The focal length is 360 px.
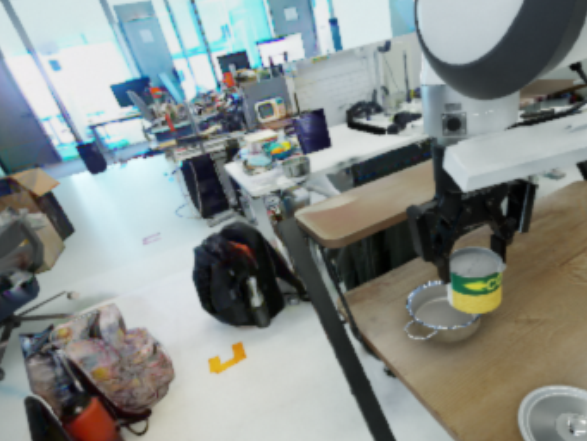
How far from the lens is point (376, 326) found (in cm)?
48.6

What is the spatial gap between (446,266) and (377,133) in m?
1.55

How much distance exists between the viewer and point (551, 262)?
504 millimetres

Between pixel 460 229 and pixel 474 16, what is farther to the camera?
pixel 460 229

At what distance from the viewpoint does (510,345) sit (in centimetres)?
39.4

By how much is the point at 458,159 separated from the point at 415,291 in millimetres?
269

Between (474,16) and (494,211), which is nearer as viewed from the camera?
(474,16)

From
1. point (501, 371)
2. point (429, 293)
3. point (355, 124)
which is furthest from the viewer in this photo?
point (355, 124)

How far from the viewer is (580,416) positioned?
29.8cm

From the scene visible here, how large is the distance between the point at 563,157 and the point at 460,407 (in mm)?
264

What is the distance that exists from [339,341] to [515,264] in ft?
0.99

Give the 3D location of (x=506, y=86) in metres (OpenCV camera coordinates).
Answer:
(0.121, -0.075, 0.193)

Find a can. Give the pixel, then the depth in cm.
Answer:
(479, 293), 38.2 cm

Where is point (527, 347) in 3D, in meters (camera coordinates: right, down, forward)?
(0.279, 0.151, 0.385)

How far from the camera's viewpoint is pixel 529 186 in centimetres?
35.7

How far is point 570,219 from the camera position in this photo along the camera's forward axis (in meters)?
0.59

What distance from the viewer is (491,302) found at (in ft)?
1.27

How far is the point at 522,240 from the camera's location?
1.883ft
